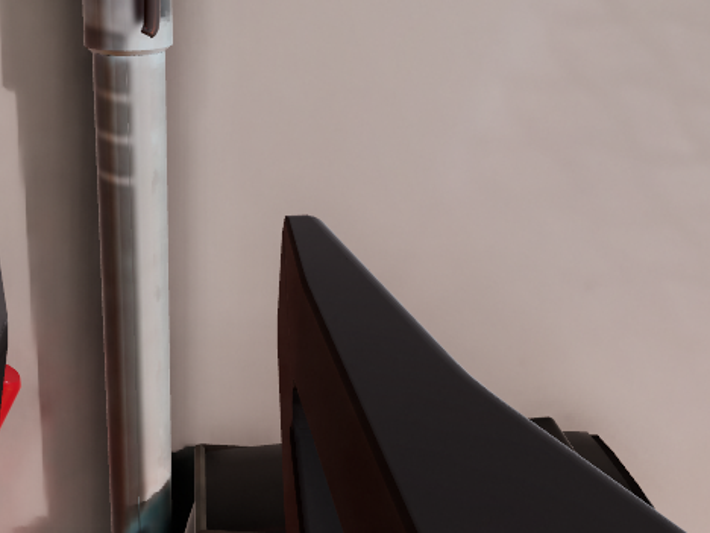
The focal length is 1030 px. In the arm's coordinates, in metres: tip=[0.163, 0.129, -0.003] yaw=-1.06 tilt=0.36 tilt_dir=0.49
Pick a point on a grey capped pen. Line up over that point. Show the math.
Grey capped pen: at (140, 504)
Where the gripper would land: (156, 164)
Error right in the image: about -0.003 m
Error up in the image: about -0.049 m
Image right, in the arm's axes = (cos(yaw), sin(yaw)) = (cos(-1.06), sin(-1.06)) = (0.489, -0.872)
Image up, in the arm's axes = (-sin(yaw), cos(yaw)) = (0.872, 0.489)
Move = error right * image right + error up * image up = -0.003 * (0.489, -0.872) + (-0.049) * (0.872, 0.489) = (-0.044, -0.021) m
Target = tip + move = (0.163, 0.129) + (-0.044, -0.021) = (0.119, 0.108) m
Length of the move = sqrt((-0.044)^2 + (-0.021)^2) = 0.049 m
Lined up before moving (within 0.02 m)? 0.049 >= 0.02, so no
